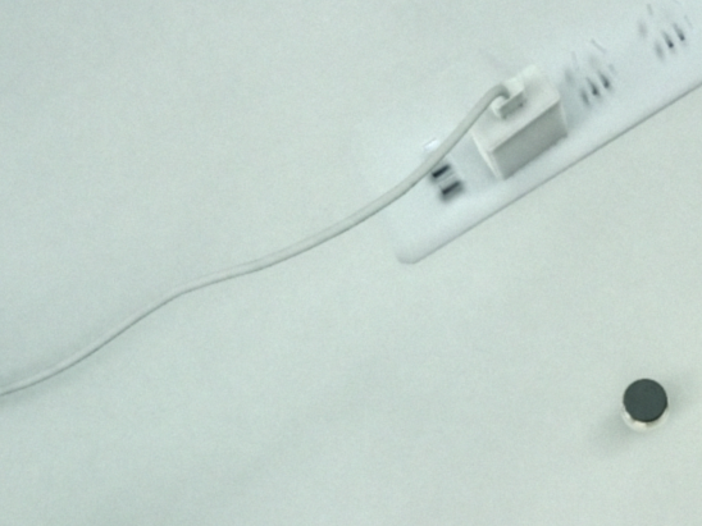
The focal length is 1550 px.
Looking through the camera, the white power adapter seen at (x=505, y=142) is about 0.687 meters away.
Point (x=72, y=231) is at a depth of 0.771 meters.
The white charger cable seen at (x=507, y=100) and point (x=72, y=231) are 0.234 meters apart.
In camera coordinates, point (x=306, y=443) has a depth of 0.725 meters.
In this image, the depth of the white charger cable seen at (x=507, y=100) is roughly 0.669 meters.
